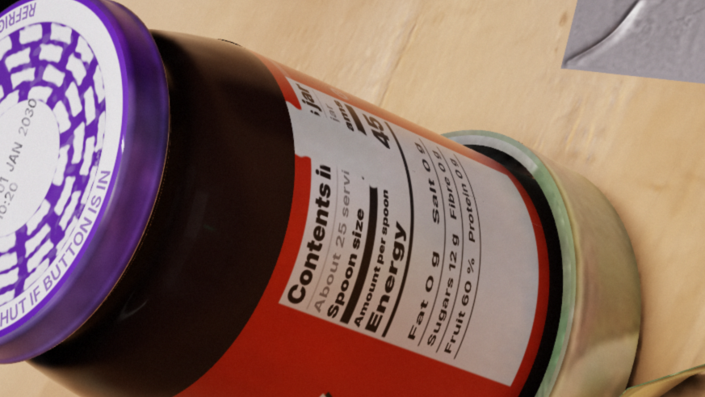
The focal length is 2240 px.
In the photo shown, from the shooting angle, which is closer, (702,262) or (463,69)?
(702,262)

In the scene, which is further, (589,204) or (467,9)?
(467,9)

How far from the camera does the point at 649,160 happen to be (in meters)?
0.46

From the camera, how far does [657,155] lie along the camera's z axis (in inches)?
18.12

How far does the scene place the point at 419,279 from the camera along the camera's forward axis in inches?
16.10

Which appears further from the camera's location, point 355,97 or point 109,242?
point 355,97

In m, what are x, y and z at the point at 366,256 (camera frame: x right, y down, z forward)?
(0.002, 0.010, 0.400)

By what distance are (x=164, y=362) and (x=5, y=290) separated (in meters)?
0.03

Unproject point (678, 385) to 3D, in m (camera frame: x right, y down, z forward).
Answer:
(0.064, 0.037, 0.439)

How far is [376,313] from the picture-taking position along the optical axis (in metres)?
0.40

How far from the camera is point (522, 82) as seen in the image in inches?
19.45

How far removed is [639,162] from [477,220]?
5.4 centimetres

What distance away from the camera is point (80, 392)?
0.40 m

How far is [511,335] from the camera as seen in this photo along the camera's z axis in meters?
0.43

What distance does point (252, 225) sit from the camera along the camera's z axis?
0.38m

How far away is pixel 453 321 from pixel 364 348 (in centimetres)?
2.1

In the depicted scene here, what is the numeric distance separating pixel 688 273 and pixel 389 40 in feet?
0.38
